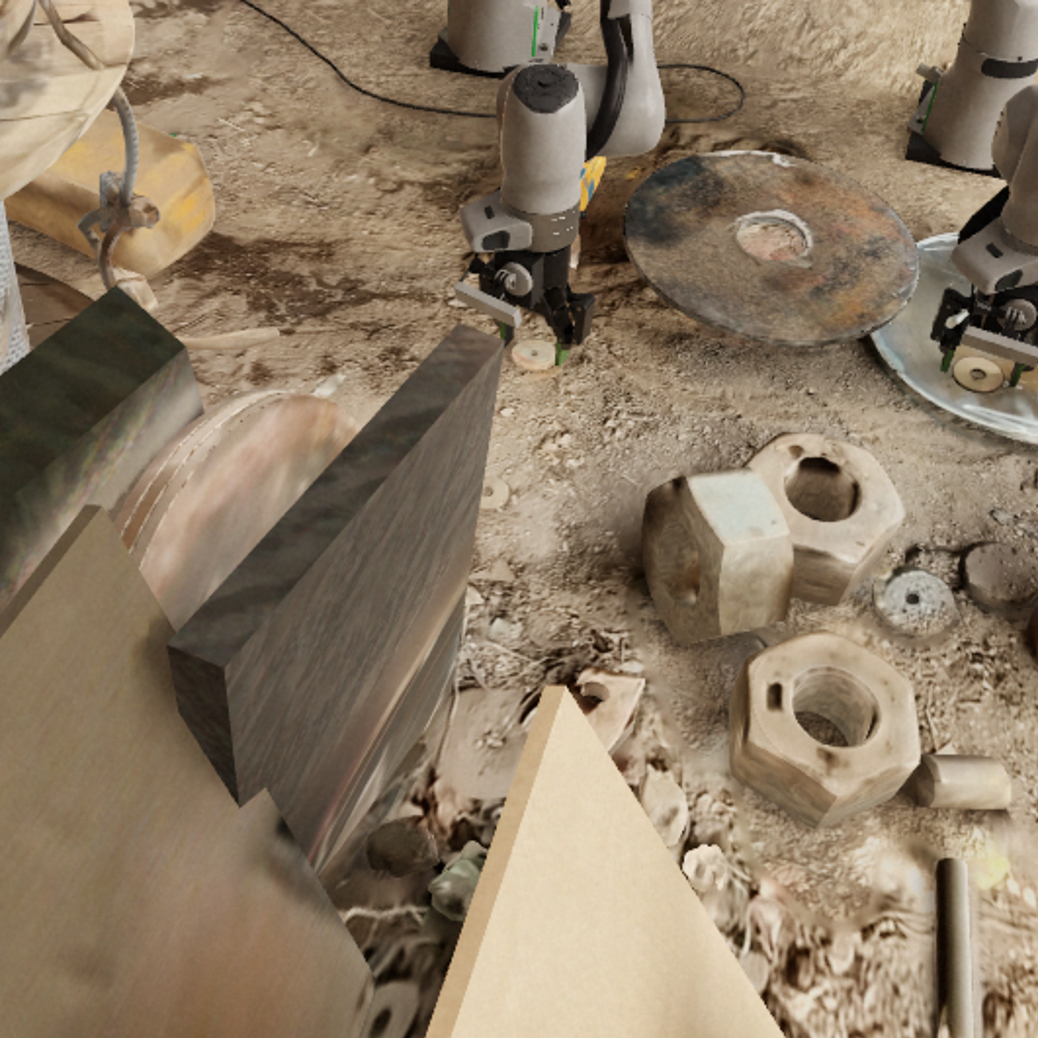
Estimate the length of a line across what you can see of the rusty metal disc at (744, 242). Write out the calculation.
Real size ≈ 37.0 cm
Edge pixels: (623, 218), (918, 277)
Size in the image = sqrt((918 - 623)^2 + (277 - 218)^2) = 301 px
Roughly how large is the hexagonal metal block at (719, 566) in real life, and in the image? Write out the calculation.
Real size ≈ 15.4 cm
Edge pixels: (700, 473), (734, 633)
Size in the image = sqrt((734 - 700)^2 + (633 - 473)^2) = 164 px
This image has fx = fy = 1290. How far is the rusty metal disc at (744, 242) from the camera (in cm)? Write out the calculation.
Distance = focal length * real size / size in the image = 1290 * 37.0 / 301 = 158.6 cm
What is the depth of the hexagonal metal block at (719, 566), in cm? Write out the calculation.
Distance = focal length * real size / size in the image = 1290 * 15.4 / 164 = 121.1 cm
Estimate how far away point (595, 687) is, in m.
1.20
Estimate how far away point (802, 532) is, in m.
1.28
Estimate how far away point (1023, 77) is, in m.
1.76
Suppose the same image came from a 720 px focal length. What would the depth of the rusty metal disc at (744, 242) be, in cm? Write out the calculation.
Distance = focal length * real size / size in the image = 720 * 37.0 / 301 = 88.5 cm
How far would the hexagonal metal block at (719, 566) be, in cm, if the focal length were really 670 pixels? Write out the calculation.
Distance = focal length * real size / size in the image = 670 * 15.4 / 164 = 62.9 cm
